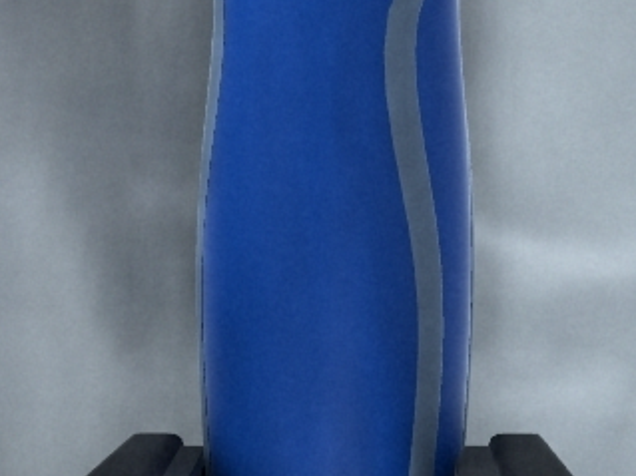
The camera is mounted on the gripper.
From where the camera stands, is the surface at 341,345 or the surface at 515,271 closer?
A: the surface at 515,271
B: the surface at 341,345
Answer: B
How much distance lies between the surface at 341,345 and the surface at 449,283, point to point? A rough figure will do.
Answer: 1 cm
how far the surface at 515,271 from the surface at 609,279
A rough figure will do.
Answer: 1 cm
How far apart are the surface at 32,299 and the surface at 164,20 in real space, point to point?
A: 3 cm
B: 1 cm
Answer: A
